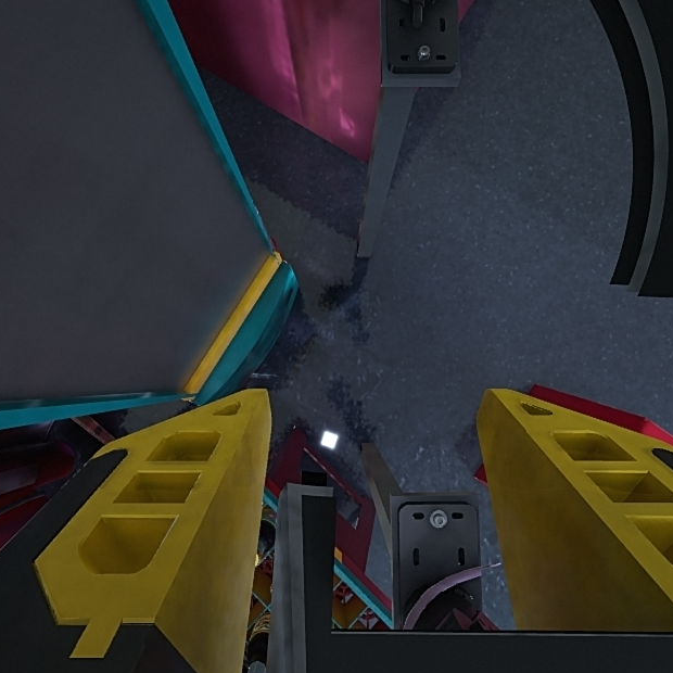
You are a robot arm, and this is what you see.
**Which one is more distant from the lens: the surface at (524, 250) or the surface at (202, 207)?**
the surface at (524, 250)

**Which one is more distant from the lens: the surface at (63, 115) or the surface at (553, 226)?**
the surface at (553, 226)

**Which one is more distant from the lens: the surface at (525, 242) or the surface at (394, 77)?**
the surface at (525, 242)

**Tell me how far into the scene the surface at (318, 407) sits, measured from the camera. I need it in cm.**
around 132cm

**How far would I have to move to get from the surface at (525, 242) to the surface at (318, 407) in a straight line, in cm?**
around 85cm

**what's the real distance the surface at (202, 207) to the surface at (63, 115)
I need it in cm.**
around 28cm

